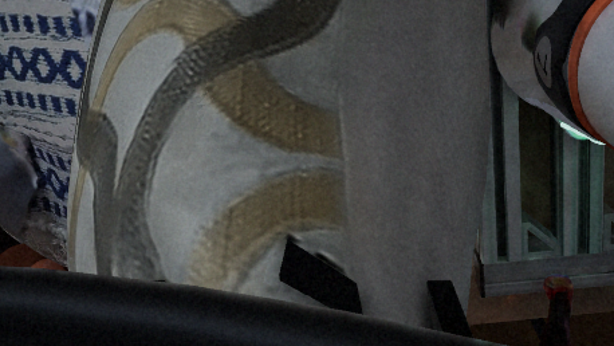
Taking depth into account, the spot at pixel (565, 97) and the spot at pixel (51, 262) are 68.3 cm apart.
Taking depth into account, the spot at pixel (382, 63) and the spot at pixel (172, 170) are 8.3 cm apart.
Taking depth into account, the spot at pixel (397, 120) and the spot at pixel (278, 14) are 5.5 cm apart.
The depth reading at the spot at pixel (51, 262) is 84.7 cm.
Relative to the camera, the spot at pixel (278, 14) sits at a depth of 22.2 cm.
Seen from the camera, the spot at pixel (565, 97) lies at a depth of 40.5 cm.
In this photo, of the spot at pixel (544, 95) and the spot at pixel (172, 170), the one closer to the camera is the spot at pixel (172, 170).
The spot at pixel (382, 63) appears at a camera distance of 22.4 cm.
